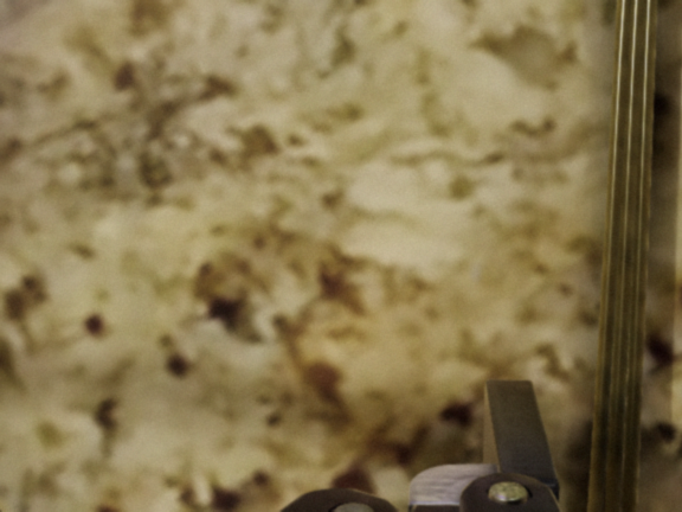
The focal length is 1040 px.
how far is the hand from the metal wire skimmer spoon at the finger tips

4.6 cm

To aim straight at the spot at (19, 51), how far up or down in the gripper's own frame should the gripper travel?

Up 6.0 cm

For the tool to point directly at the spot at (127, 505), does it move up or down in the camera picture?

Down

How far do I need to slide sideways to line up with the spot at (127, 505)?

Left 9.0 cm

